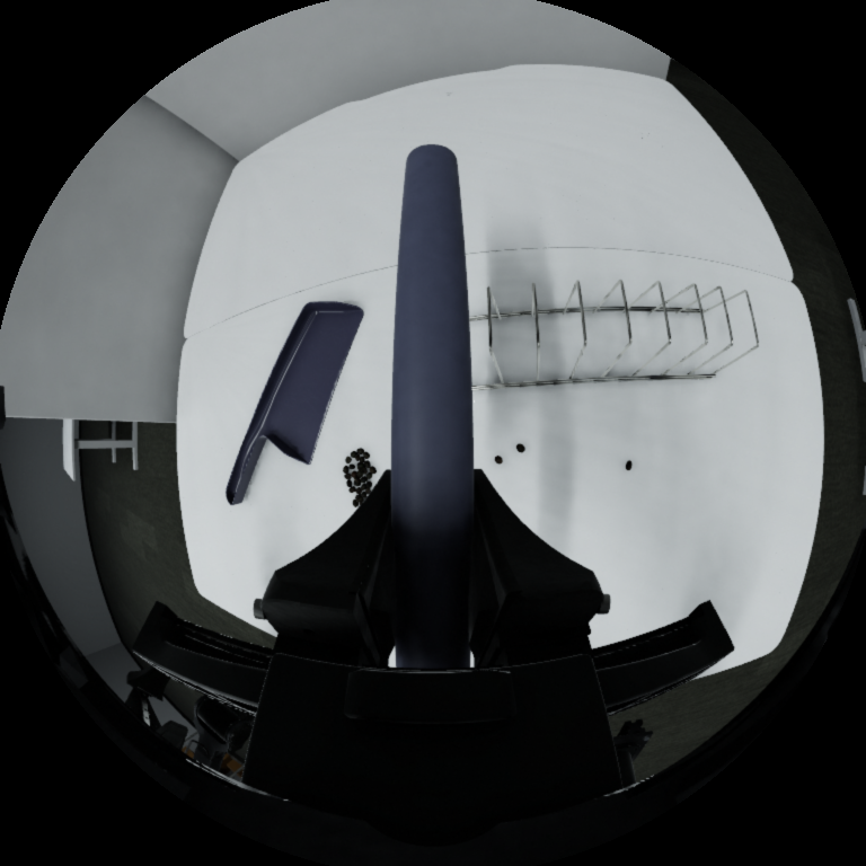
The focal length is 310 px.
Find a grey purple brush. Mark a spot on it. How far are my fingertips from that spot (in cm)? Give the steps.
Where the fingertips would meet: at (432, 486), depth ≈ 12.2 cm
Grey purple brush: at (422, 464), depth ≈ 8.7 cm
Forward = object depth - fingertip depth = 8.7 - 12.2 = -3.5 cm
Right of the fingertips ≈ -0.3 cm
Down from the fingertips ≈ -1.3 cm
Straight-line distance = √(forward² + right² + down²) = √((-3.5)² + (-0.3)² + (-1.3)²) = 3.7 cm
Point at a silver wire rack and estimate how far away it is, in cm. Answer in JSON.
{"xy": [515, 312], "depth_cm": 30.9}
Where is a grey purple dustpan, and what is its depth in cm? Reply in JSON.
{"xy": [312, 389], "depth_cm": 39.4}
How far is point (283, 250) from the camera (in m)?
0.428
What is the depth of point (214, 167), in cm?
46.9
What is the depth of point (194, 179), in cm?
42.7
